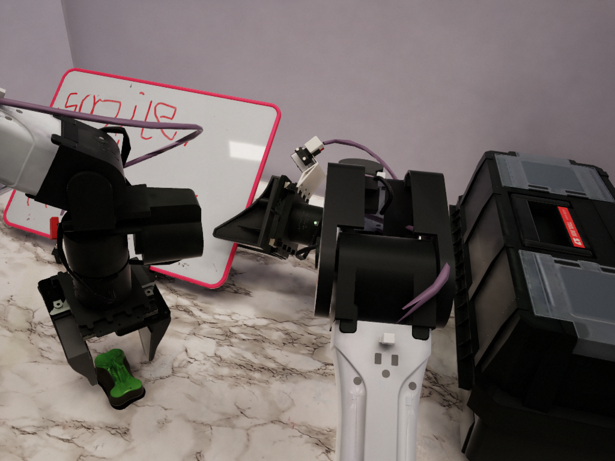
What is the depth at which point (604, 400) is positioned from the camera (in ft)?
1.502

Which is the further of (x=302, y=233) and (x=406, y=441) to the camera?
(x=302, y=233)

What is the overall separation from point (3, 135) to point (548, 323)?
0.475m

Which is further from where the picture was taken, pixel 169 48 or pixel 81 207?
pixel 169 48

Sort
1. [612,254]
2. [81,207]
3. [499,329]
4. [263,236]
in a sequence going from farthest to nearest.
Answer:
[263,236] > [612,254] > [499,329] > [81,207]

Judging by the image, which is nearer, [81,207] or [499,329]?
[81,207]

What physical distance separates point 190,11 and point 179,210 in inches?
24.31

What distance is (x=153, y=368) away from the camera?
63.0 cm

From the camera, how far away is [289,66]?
3.055 ft

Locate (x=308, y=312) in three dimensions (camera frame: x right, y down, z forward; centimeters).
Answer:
(0.1, 12.0, 73.6)

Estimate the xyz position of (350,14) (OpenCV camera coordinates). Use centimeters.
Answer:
(7.2, -36.3, 84.7)

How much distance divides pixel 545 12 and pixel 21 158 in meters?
0.721

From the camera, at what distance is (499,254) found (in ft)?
1.801

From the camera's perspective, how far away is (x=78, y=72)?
874 mm

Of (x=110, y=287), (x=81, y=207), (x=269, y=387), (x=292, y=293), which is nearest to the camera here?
(x=81, y=207)

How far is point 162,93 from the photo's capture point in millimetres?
821

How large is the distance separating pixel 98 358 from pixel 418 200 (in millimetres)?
449

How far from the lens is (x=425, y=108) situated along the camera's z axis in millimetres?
876

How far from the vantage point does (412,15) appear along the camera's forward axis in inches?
31.96

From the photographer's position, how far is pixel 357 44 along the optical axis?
0.867 metres

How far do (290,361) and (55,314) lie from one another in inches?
11.24

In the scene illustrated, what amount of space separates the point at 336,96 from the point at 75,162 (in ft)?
1.972

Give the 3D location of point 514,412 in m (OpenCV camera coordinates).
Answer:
(0.194, 0.170, 0.472)
